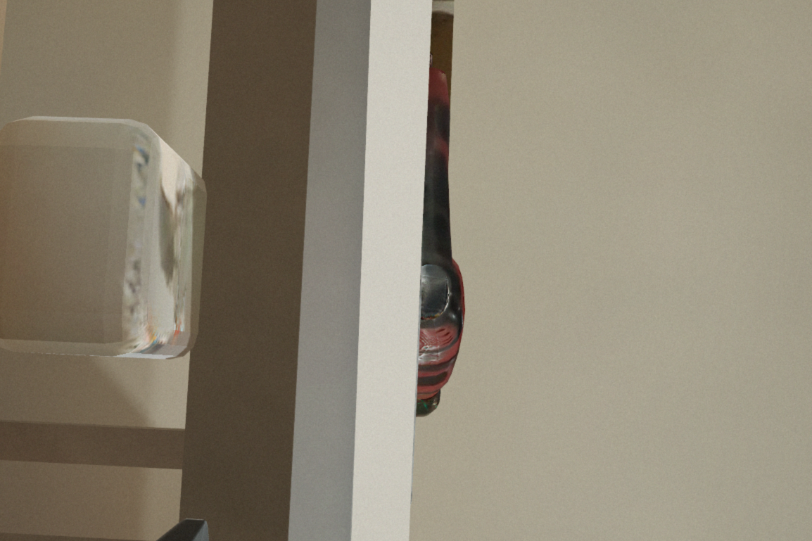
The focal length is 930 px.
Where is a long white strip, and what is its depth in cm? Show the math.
Pixel: (390, 96)
Opposite edges: (361, 266), (420, 268)
Apparent size = √((420 - 361)² + (268 - 266)²) = 59 px
True size ≈ 1.6 cm
Depth = focal length · true size / apparent size = 930 · 1.6 / 59 = 25.2 cm
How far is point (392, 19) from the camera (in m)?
0.252
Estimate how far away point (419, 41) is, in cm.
25.3
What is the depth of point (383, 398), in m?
0.263
